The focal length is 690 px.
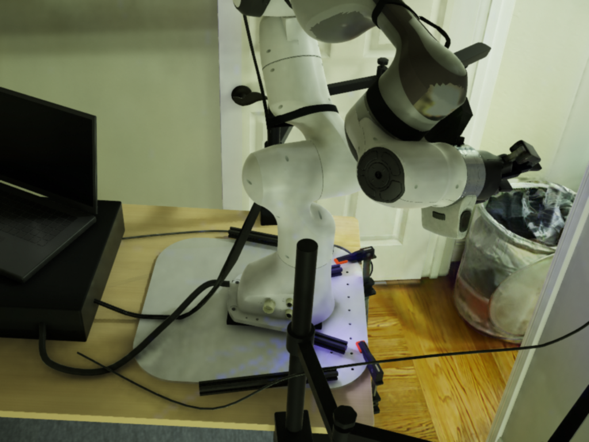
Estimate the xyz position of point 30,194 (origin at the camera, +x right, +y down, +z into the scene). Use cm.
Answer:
(-59.8, -5.9, 156.6)

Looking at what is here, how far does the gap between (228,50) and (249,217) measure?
3.146ft

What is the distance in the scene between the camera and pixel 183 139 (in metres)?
2.464

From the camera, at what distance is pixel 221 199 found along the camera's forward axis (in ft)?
8.689

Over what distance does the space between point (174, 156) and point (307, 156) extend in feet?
4.537

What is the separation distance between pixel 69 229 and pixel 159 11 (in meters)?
0.965

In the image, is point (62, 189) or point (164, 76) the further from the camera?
point (164, 76)

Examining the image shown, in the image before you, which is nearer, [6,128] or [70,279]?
[70,279]

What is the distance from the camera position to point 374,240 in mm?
2704

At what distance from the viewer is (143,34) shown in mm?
2206

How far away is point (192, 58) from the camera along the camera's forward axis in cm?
227.8

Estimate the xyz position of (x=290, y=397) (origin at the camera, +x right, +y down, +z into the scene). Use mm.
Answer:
(-7, 292, 1147)

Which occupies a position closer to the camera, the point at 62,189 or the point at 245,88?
the point at 62,189

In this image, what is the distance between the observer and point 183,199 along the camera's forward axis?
8.615 feet

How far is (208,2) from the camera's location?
85.34 inches

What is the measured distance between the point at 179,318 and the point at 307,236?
13.27 inches

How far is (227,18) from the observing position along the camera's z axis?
2.073m

